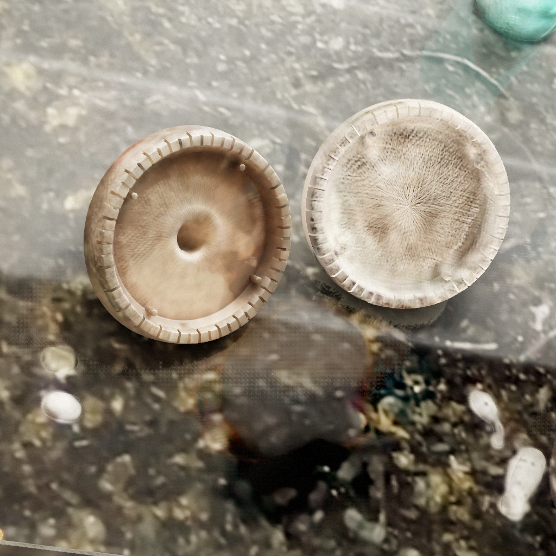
3D dist the spot at pixel (272,178) to the brown notched disc at (177,271) - 5 cm
the spot at pixel (480,154) z distance from camera - 58 cm
distance camera to the spot at pixel (323,224) - 57 cm
sensor-to-brown notched disc at (177,271) distance - 54 cm
the spot at pixel (310,218) camera distance - 57 cm
the spot at pixel (233,275) camera range - 55 cm
distance camera to the spot at pixel (466,146) - 58 cm
